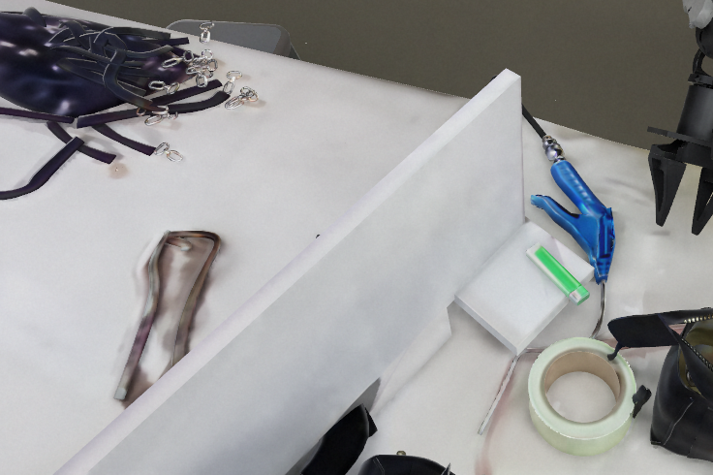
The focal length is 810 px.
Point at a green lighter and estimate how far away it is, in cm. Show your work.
Pixel: (564, 285)
Edges: (530, 247), (583, 300)
Size in pixels = √((583 - 530)² + (300 - 247)²) = 75 px
True size ≈ 8.7 cm
Distance = focal length × true size / size in pixels = 810 × 8.7 / 75 = 94.0 cm
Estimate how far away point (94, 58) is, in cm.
123.6
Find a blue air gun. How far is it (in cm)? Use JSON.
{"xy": [585, 227], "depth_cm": 100.8}
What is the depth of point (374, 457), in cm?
72.0
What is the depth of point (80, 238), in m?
1.097
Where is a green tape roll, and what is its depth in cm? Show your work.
Pixel: (590, 442)
Edges: (582, 337), (582, 456)
Size in pixels = 456 - 337 = 119 px
True size ≈ 12.3 cm
Distance = focal length × true size / size in pixels = 810 × 12.3 / 119 = 83.7 cm
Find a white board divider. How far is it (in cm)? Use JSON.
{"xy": [384, 248], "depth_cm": 73.6}
